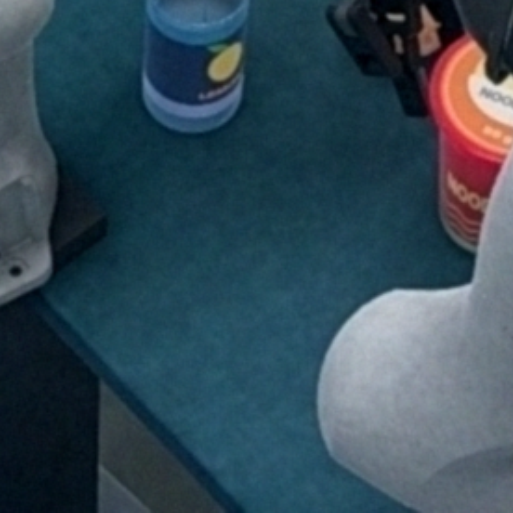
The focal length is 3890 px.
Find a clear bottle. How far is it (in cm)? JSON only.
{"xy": [183, 45], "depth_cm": 245.5}
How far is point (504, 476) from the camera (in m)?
1.94
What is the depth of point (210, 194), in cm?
250.4
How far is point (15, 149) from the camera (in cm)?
238.1
